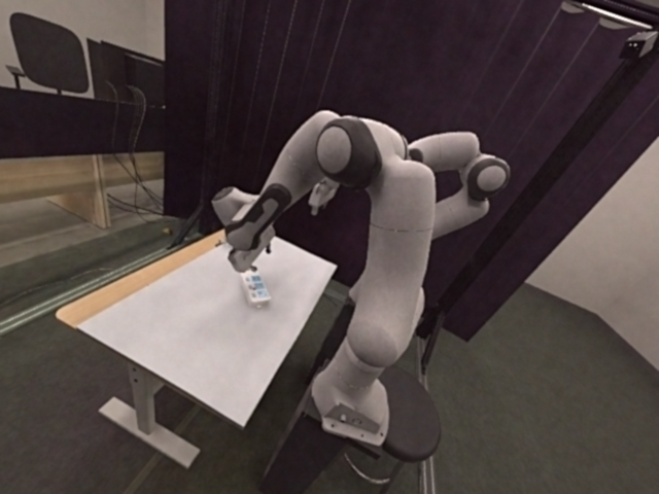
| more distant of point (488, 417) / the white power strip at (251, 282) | Point (488, 417). |
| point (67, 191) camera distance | 149 cm. |
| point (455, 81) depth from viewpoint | 144 cm. |
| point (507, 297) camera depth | 182 cm. |
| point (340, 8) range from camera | 148 cm. |
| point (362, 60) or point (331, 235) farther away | Point (331, 235). |
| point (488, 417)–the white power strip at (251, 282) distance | 177 cm. |
